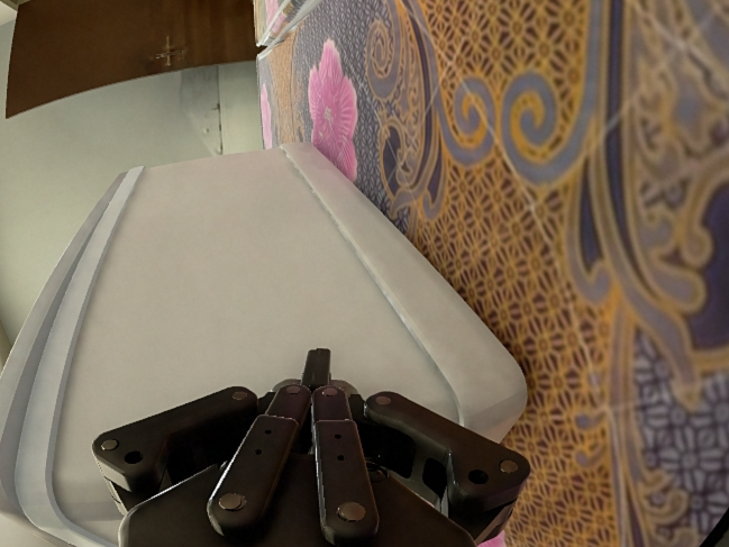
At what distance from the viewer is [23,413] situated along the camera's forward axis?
0.387ft

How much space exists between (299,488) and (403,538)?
2.9 centimetres

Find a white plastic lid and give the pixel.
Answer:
(7,409)

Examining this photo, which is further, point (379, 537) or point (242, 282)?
point (242, 282)

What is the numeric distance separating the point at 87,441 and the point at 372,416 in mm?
151

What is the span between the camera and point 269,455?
7.7cm

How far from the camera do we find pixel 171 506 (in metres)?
0.061

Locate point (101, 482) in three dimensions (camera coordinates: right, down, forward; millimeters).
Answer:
(-123, 99, 112)

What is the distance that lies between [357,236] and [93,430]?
238 mm

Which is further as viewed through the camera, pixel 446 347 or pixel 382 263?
pixel 382 263

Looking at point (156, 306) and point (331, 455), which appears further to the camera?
point (156, 306)

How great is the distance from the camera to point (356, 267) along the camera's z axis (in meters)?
0.265

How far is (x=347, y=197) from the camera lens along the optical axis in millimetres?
357

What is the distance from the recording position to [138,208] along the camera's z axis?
1.100 feet

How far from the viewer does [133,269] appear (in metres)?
0.245

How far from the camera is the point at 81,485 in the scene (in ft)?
0.350

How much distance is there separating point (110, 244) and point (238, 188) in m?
0.161

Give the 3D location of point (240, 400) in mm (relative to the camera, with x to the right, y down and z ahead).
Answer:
(-41, 42, 107)
